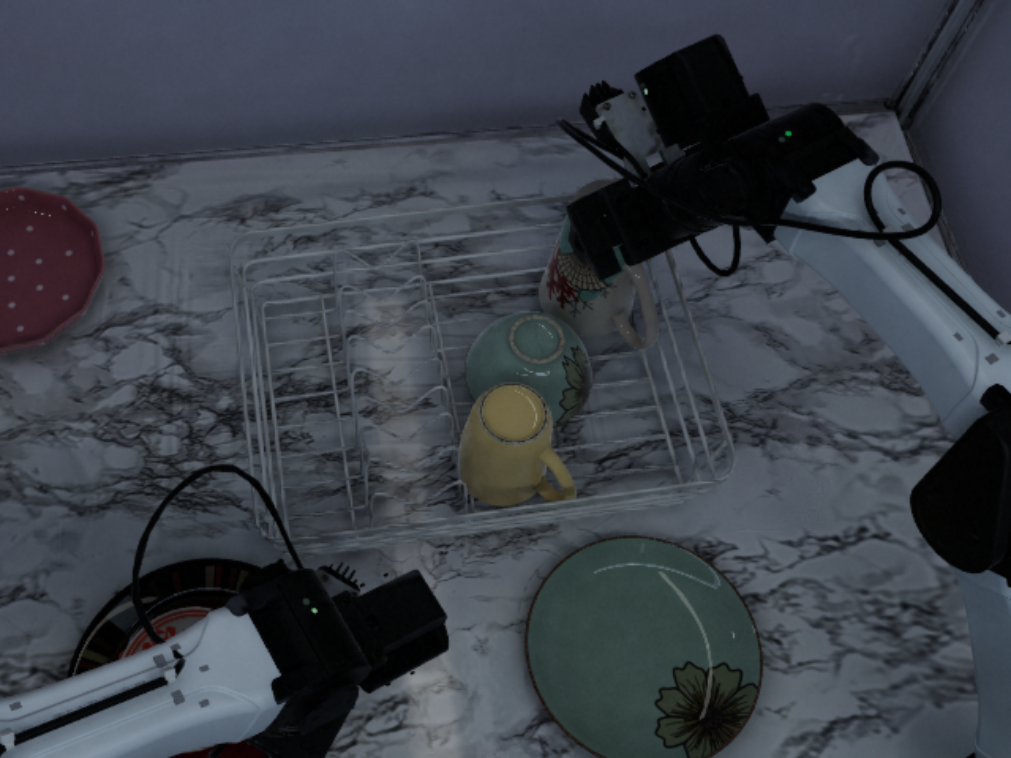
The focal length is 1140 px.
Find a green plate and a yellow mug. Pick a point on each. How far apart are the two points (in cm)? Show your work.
Green plate: at (615, 687), depth ≈ 96.6 cm
Yellow mug: at (511, 474), depth ≈ 96.5 cm
Gap across the image ≈ 20.2 cm
Depth gap = 96.6 − 96.5 = 0.1 cm
Distance = √(gap across the image² + depth gap²) = √(20.2² + 0.1²) = 20.2 cm
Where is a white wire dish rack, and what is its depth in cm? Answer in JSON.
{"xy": [346, 544], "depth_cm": 97.2}
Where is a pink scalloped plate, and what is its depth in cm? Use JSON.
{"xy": [8, 289], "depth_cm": 114.9}
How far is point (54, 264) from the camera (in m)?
1.165
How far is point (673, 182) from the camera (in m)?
0.843
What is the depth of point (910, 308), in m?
0.675
